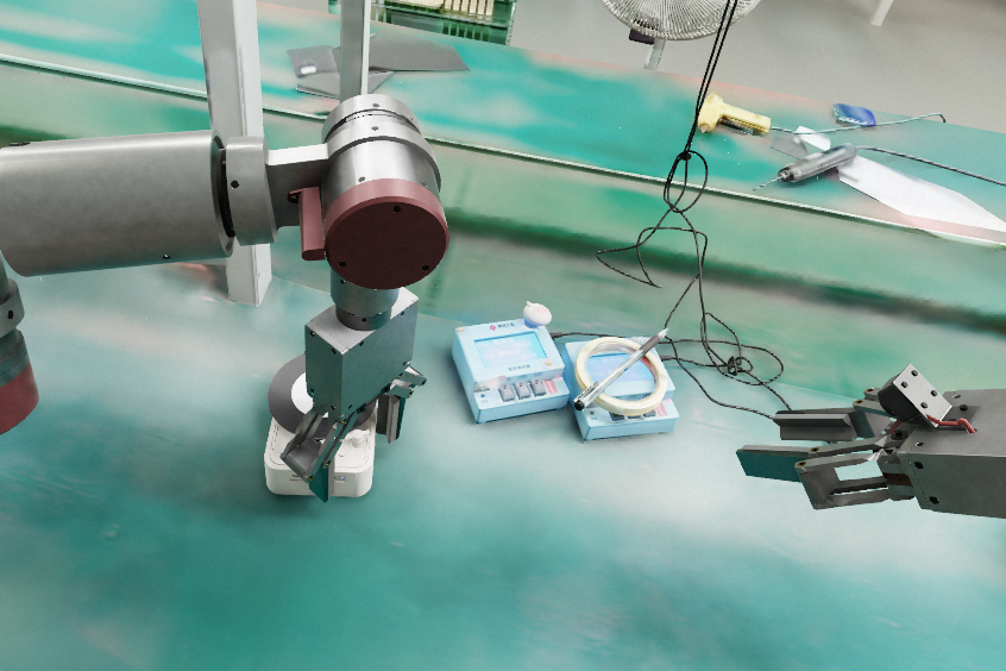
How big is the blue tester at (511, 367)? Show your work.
True size ≈ 10.9 cm
Edges: (460, 377), (561, 359)
Size in the image = √((561 - 460)² + (377 - 359)²) = 103 px
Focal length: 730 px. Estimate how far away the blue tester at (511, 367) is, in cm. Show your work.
Depth = focal length · true size / size in the image = 730 · 10.9 / 103 = 77.3 cm
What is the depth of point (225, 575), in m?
0.611
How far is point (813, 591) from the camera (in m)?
0.658
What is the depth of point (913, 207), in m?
1.189
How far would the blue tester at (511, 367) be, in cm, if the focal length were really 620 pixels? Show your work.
Depth = focal length · true size / size in the image = 620 · 10.9 / 103 = 65.6 cm
